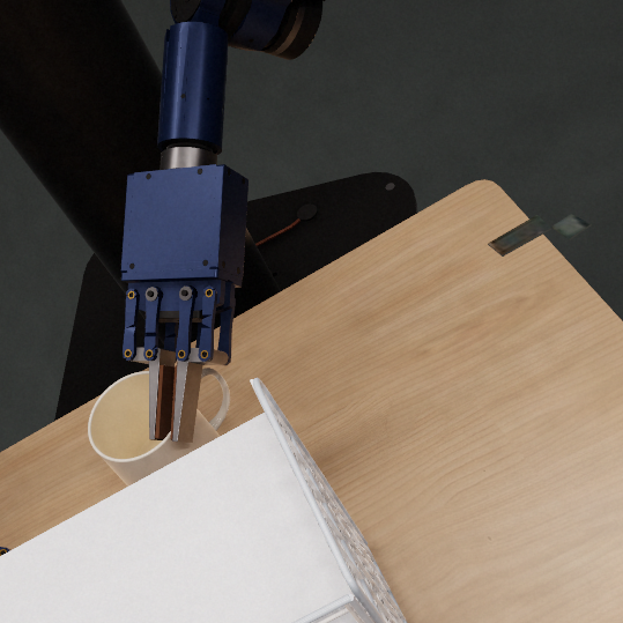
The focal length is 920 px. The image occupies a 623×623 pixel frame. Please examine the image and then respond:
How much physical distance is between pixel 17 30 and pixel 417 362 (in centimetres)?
41.9

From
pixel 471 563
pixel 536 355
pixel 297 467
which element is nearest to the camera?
pixel 297 467

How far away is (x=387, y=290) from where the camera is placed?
82.4 cm

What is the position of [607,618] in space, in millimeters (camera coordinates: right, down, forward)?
(188, 197, 607)

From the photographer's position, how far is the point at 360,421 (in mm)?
752

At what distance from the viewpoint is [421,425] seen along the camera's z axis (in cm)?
73.3

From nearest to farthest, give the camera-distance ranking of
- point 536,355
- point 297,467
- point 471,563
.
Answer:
1. point 297,467
2. point 471,563
3. point 536,355

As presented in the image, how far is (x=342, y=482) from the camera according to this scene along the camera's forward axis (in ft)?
2.372

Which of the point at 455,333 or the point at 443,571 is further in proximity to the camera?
the point at 455,333

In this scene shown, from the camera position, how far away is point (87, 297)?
1294 mm

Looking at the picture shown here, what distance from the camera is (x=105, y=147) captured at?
835 mm

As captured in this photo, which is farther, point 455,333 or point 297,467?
point 455,333

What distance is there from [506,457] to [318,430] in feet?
0.497

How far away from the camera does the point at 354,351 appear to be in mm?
795

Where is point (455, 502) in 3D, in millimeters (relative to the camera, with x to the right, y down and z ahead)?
(105, 140, 685)

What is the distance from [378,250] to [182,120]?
25.7cm

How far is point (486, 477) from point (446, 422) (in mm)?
57

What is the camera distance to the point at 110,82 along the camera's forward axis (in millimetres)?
805

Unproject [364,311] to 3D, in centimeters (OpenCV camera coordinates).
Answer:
(4.6, 0.1, 81.8)

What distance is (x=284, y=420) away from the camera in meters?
0.543

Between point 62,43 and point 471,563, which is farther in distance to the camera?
point 62,43

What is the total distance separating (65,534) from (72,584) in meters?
0.033

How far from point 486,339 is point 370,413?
110mm
